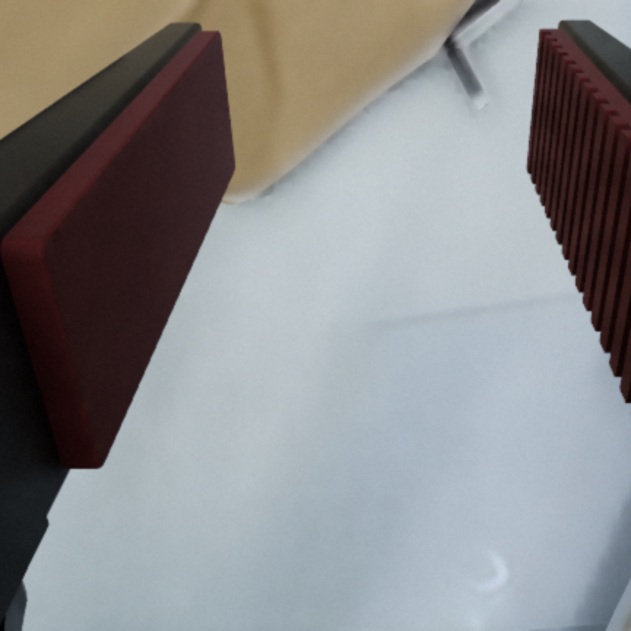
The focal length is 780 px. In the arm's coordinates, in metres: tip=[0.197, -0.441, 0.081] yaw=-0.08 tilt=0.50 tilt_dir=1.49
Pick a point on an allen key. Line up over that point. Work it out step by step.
Allen key: pixel (475, 88)
Going straight down, the gripper lands at: (385, 192)
Error right in the image: about 0.027 m
Error up in the image: about 0.030 m
Image right, in the arm's axes = (cos(yaw), sin(yaw)) = (cos(-0.08), sin(-0.08)) = (0.997, -0.080)
Image up, in the arm's axes = (-sin(yaw), cos(yaw)) = (0.080, 0.997)
Move = error right * image right + error up * image up = 0.027 * (0.997, -0.080) + 0.030 * (0.080, 0.997) = (0.029, 0.028) m
New position = tip + move = (0.197, -0.441) + (0.029, 0.028) = (0.226, -0.413) m
Distance to move = sqrt(0.029^2 + 0.028^2) = 0.040 m
Already lined up (within 0.02 m)? 0.040 >= 0.02, so no
